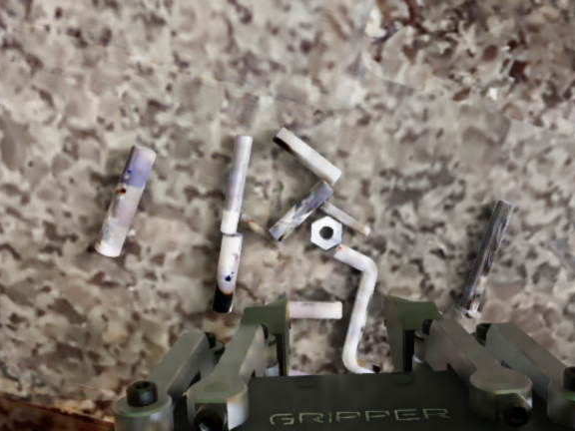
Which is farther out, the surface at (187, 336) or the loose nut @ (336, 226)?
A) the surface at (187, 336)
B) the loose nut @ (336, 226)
B)
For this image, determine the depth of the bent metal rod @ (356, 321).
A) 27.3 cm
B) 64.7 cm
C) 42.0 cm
A)
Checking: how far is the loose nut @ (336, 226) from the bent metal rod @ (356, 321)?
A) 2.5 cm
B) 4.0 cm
B)
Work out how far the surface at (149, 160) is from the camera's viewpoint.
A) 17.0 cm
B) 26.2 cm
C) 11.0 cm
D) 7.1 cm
B)
